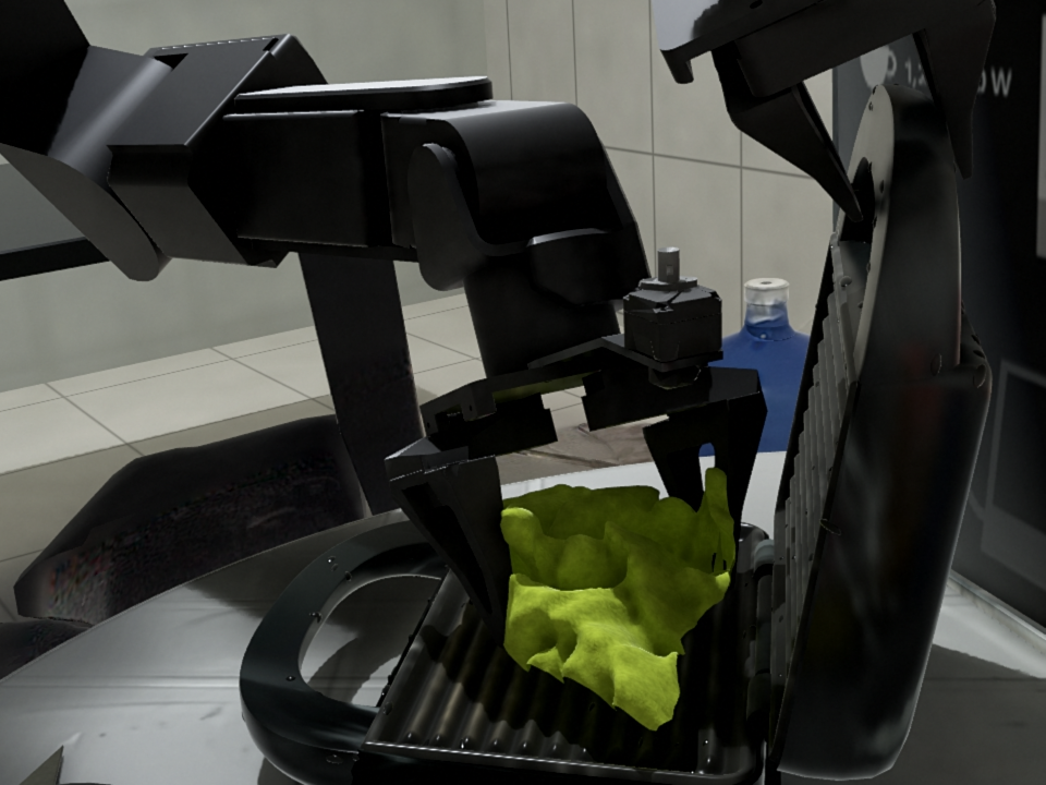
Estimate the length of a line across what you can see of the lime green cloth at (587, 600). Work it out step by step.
True span ≈ 8.4 cm
Edge pixels: (507, 603), (723, 597)
Span in the image = √((723 - 507)² + (603 - 597)²) = 216 px
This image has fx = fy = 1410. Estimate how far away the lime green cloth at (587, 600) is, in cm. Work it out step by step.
Depth = focal length × true span / span in the image = 1410 × 8.4 / 216 = 54.8 cm
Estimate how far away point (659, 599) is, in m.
0.517
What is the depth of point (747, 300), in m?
2.050
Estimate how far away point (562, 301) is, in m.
0.544
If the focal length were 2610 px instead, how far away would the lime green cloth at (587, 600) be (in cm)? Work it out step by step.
Depth = focal length × true span / span in the image = 2610 × 8.4 / 216 = 101.5 cm
